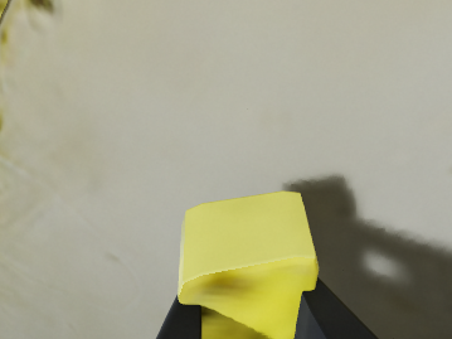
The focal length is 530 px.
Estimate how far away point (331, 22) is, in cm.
15.5
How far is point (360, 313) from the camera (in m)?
0.218
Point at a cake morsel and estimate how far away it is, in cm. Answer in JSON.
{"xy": [261, 258], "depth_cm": 7.8}
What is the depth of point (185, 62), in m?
0.179
